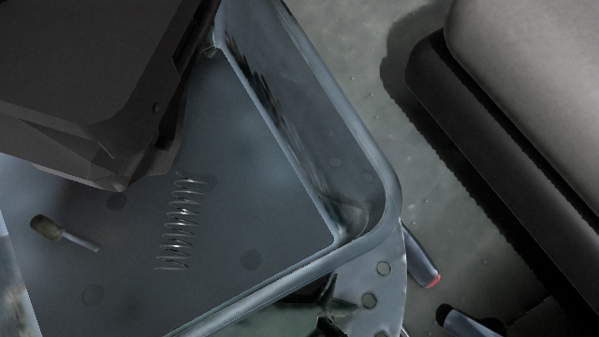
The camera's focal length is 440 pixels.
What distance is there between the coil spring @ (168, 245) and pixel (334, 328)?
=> About 7.7 cm.
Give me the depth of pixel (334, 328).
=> 18.6 cm, roughly.
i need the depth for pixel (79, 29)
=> About 7.1 cm from the camera.
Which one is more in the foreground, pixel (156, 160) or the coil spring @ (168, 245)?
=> That's pixel (156, 160).
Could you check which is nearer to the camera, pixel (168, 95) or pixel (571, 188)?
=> That's pixel (168, 95).
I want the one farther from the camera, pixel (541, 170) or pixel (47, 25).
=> My answer is pixel (541, 170).
